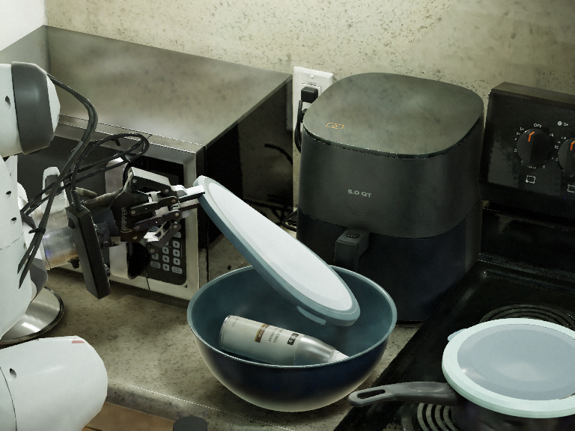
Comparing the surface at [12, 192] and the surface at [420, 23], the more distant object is the surface at [420, 23].
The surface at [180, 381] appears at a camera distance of 2.81 m.
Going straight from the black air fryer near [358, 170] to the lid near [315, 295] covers 0.28 m.
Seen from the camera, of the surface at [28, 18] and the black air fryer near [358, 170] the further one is the surface at [28, 18].
